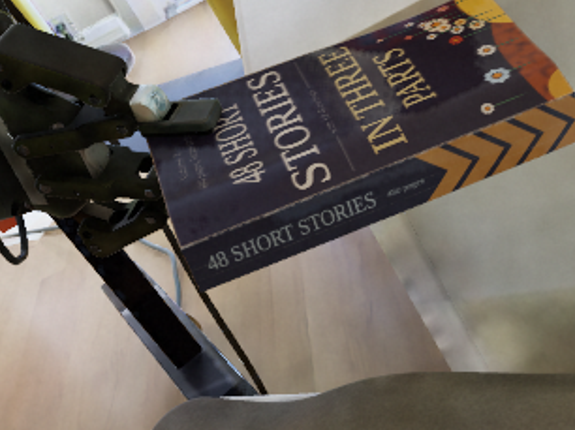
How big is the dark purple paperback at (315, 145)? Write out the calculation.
Real size ≈ 18.8 cm
Edges: (165, 206), (544, 54)
Apparent size = √((544 − 165)² + (206 − 54)²) = 408 px
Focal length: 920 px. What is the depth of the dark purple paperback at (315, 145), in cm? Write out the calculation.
Distance = focal length × real size / apparent size = 920 × 18.8 / 408 = 42.4 cm
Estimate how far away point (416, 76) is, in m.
0.442
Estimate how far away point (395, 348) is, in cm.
129.3
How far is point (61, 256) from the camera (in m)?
1.939
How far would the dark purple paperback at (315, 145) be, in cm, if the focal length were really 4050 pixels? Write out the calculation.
Distance = focal length × real size / apparent size = 4050 × 18.8 / 408 = 186.6 cm
